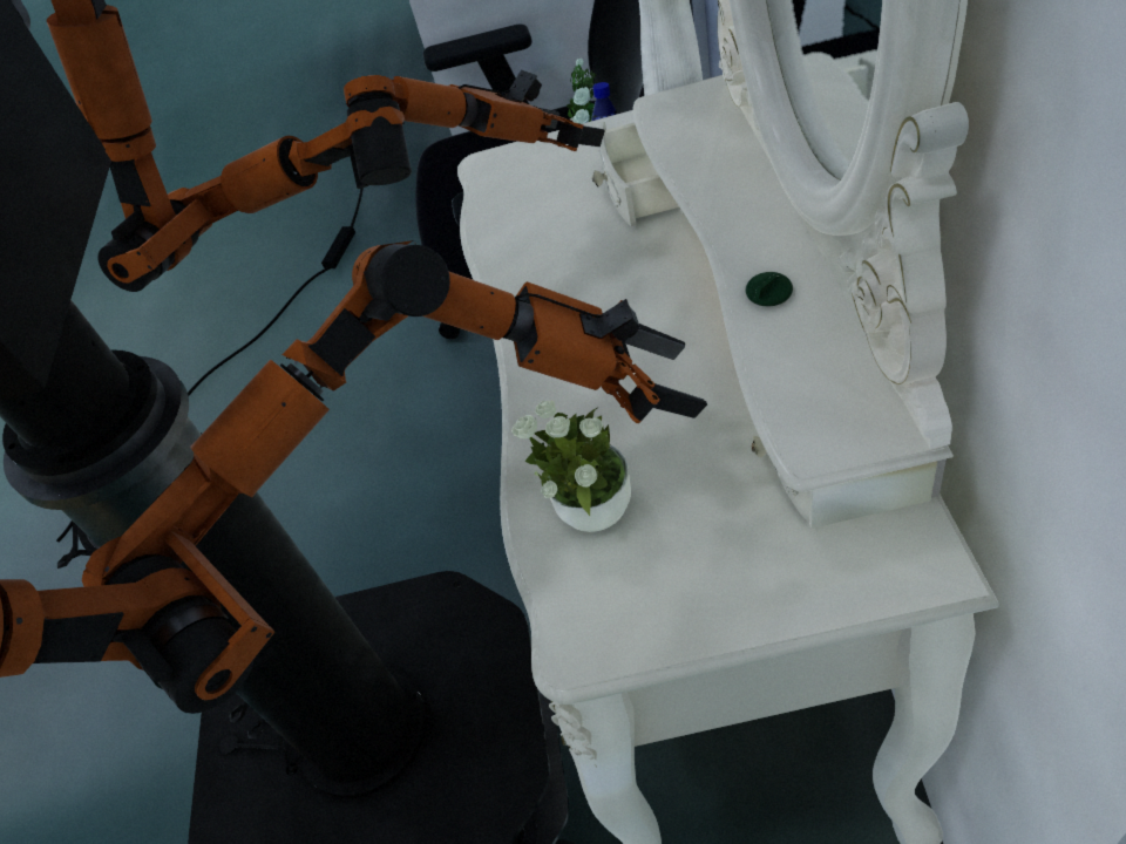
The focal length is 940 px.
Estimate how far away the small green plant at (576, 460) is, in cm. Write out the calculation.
True size ≈ 15.5 cm
Opposite edges: (545, 401), (610, 526)
Size in pixels = √((610 - 545)² + (526 - 401)²) = 141 px
Distance = focal length · true size / size in pixels = 940 · 15.5 / 141 = 103.3 cm
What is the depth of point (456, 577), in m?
1.479
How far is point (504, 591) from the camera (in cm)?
191.6
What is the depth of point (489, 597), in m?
1.443
